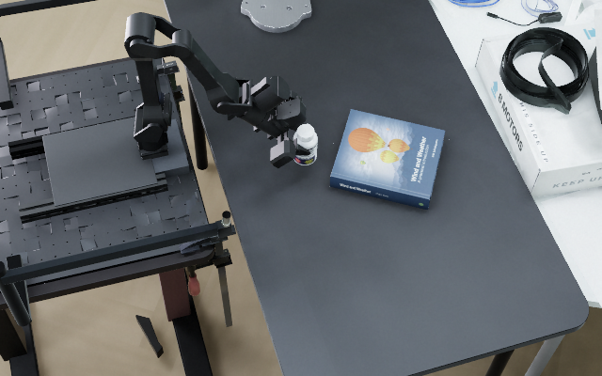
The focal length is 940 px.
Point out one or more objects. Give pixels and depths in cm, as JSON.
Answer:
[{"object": "white bottle", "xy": [310, 157], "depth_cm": 218.2}, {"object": "blue book", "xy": [384, 154], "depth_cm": 223.5}, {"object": "coiled black strap", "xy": [578, 61], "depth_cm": 232.0}, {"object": "black adapter", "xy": [556, 15], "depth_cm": 256.8}]

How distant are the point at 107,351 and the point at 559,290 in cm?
135.0

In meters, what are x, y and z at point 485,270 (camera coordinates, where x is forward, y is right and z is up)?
(2.121, 0.415, -0.185)

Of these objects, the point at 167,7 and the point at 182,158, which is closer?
the point at 182,158

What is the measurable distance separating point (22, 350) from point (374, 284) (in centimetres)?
115.8

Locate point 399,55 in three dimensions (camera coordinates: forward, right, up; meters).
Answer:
(2.467, 0.257, 0.345)

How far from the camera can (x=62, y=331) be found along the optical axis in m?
2.81

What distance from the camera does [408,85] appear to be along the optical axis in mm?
2413

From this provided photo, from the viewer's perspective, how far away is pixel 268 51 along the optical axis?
2463 mm

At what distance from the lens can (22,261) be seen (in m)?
2.03

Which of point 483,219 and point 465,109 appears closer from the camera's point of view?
point 483,219

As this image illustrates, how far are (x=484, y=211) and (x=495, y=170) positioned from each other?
0.407ft

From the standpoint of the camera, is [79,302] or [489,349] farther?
[79,302]

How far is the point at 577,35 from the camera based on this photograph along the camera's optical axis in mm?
2407

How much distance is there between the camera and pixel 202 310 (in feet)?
9.37

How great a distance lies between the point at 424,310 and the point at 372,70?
691 mm

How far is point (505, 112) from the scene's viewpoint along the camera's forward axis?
2.33m

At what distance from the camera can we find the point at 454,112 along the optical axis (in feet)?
7.77
